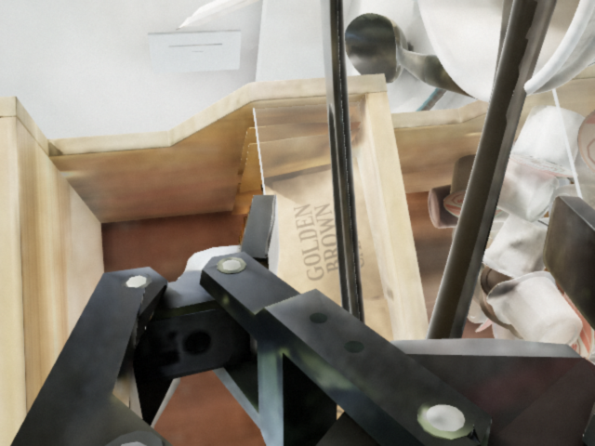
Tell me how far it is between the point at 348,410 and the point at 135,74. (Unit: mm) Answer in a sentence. From the point at 348,410 to the point at 135,74 it is 741 millimetres.
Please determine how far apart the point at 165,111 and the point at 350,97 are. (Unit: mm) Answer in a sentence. Measured in 3D, the distance from the point at 165,111 to the point at 350,97 is 659 millimetres.
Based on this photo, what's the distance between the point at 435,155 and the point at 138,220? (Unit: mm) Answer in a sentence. As the crow flies, the point at 435,155 to the point at 138,220 is 190 millimetres.
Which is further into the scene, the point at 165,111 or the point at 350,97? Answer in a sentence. Depth comparison of the point at 165,111 and the point at 350,97: the farther is the point at 165,111.
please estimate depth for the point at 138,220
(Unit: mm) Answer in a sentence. From where the picture was taken, the point at 138,220 is about 365 millimetres away.
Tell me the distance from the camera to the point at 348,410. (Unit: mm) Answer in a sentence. The photo places the point at 348,410 at a depth of 80 millimetres.
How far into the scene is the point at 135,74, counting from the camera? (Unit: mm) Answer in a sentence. The estimated depth of the point at 135,74 from the camera is 751 millimetres.
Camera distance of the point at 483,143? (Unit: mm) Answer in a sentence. The depth of the point at 483,143 is 159 millimetres.
